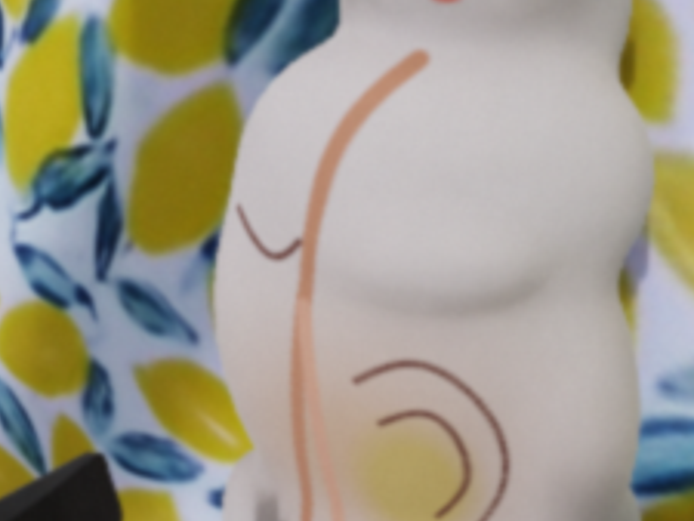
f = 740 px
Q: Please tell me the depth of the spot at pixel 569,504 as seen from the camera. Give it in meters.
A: 0.132 m.
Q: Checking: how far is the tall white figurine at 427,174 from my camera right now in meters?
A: 0.121 m.
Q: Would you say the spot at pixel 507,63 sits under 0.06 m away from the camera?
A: No.
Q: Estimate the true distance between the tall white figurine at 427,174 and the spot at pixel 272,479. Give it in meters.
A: 0.084 m.
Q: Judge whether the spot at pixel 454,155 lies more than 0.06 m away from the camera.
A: Yes.
